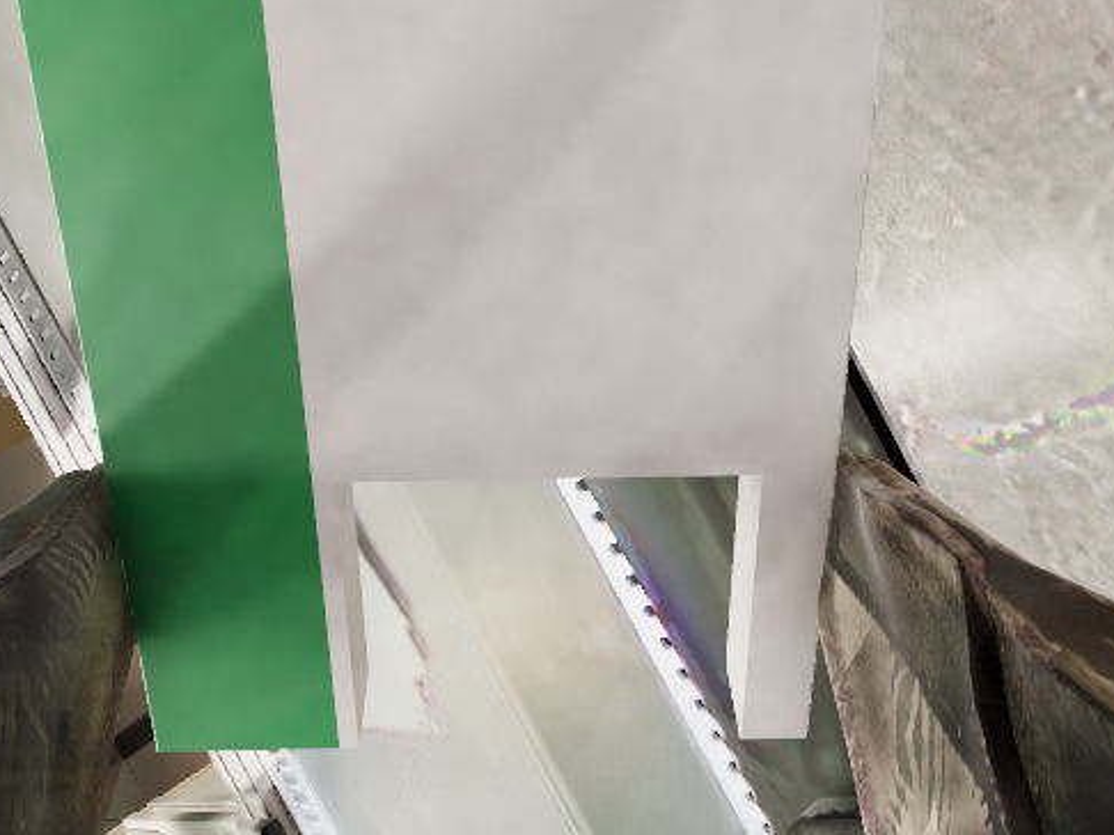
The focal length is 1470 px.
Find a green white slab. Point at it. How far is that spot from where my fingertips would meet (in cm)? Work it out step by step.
Where the fingertips would meet: pixel (478, 429), depth ~ 14.3 cm
Green white slab: pixel (516, 184), depth ~ 12.2 cm
Forward = object depth - fingertip depth = 12.2 - 14.3 = -2.1 cm
Right of the fingertips ~ 0.4 cm
Down from the fingertips ~ -2.2 cm
Straight-line distance = sqrt(forward**2 + right**2 + down**2) = sqrt((-2.1)**2 + 0.4**2 + (-2.2)**2) = 3.1 cm
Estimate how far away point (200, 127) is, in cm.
11.9
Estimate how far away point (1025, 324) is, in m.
0.305
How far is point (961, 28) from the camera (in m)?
0.287
